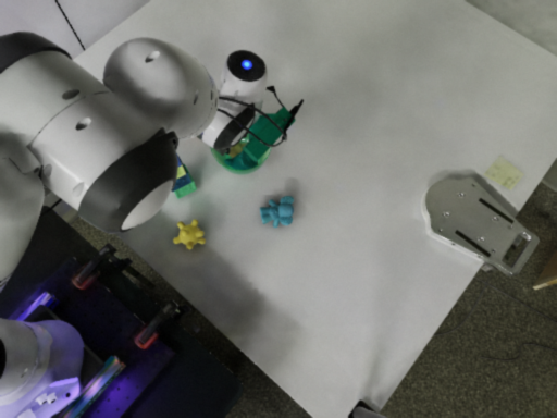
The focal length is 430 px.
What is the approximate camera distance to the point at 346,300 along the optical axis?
1.008 metres

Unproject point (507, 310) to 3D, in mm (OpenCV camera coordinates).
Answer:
(865, 384, 1636)

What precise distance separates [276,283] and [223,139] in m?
0.399

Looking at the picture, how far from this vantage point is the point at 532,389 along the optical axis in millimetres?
1538

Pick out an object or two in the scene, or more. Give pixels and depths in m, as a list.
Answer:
- metal plate (457, 206): 1.077 m
- light blue toy (277, 210): 1.054 m
- yellow toy (193, 237): 1.005 m
- sticky note (499, 169): 1.137 m

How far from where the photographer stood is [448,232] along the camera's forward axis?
1.051m

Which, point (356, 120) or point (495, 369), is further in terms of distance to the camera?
point (495, 369)

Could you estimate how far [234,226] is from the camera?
3.502 feet

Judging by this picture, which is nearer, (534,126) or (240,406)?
(534,126)

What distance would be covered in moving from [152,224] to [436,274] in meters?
0.698

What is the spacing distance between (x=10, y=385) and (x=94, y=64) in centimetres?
91.3

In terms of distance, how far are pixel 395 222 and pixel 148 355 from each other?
645 mm

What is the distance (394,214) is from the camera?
1.087 meters

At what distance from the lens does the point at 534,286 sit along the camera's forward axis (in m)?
1.654

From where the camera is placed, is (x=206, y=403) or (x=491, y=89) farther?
(x=491, y=89)

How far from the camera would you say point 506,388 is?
1537 millimetres

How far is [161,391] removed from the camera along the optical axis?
834 mm

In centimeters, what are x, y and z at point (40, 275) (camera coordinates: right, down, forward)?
(-50.0, 14.1, 91.0)
